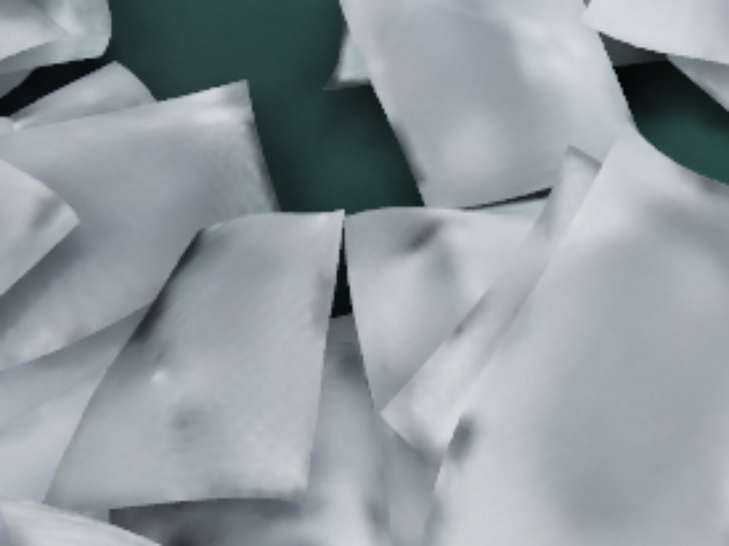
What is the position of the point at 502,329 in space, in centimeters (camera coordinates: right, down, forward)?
(2.9, 1.2, 30.0)

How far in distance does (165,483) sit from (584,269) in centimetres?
9.6

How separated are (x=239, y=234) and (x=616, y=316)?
0.10 m

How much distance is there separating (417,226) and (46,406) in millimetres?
92

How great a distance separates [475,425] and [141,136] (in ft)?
0.40

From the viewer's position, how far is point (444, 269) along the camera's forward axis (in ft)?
1.04

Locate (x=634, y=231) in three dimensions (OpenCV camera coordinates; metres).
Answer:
(0.058, -0.009, 0.303)

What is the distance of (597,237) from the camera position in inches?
11.89

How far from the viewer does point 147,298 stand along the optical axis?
1.105 feet

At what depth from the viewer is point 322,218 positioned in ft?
1.11

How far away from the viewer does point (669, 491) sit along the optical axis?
0.28 m

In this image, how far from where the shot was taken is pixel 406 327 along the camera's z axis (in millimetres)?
312

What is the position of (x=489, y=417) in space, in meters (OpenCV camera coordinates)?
(0.025, 0.028, 0.282)

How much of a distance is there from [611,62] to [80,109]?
13.9cm

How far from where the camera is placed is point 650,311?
0.964 feet

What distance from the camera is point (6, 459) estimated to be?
31.9 cm

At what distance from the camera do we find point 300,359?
31.0 cm

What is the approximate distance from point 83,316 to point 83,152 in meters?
0.04

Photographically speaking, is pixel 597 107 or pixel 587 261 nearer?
pixel 587 261
